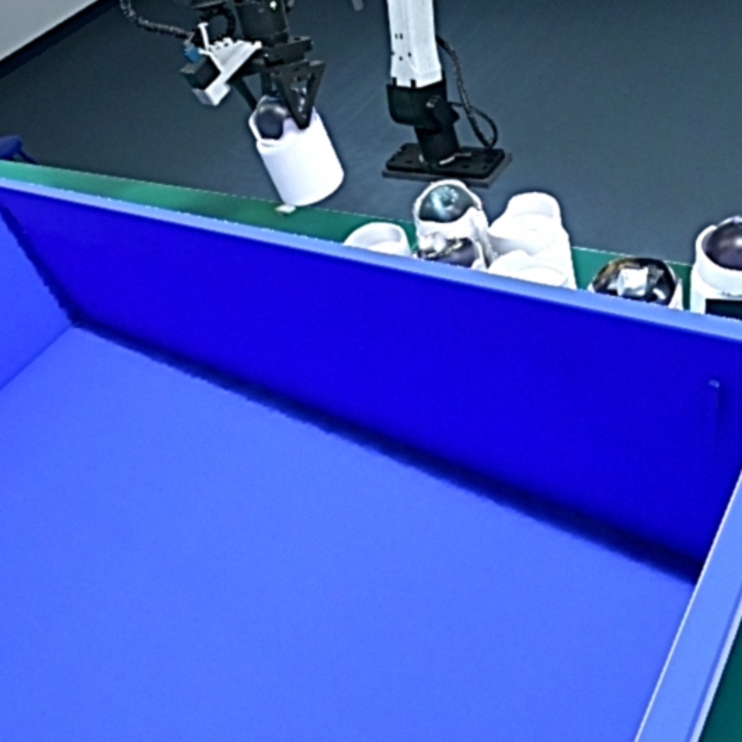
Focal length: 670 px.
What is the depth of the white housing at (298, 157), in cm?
89.6
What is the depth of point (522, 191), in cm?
231.1
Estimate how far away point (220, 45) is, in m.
0.777
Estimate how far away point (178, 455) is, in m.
0.469
